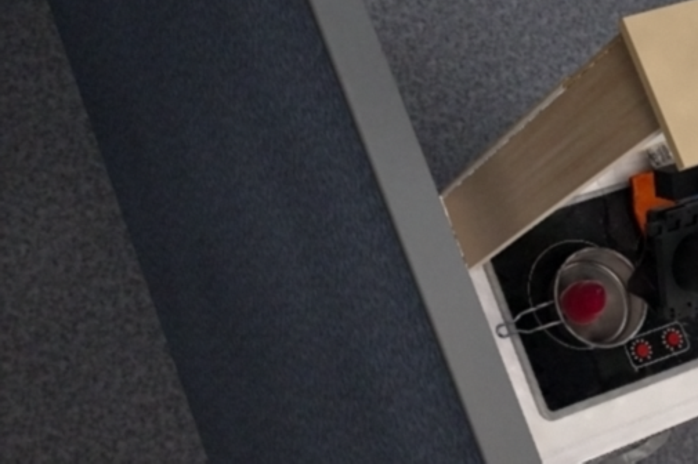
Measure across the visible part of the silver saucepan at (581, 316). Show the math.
Actual size ≈ 8.3 cm
Edge pixels: (550, 283), (611, 347)
Size in pixels = sqrt((611 - 550)^2 + (347 - 283)^2) = 88 px
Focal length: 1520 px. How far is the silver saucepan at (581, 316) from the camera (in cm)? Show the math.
Depth = focal length * actual size / size in pixels = 1520 * 8.3 / 88 = 143.4 cm
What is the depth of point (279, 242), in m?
1.415
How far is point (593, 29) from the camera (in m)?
2.317
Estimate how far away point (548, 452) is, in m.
1.404
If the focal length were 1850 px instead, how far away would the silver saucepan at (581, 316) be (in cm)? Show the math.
Depth = focal length * actual size / size in pixels = 1850 * 8.3 / 88 = 174.5 cm
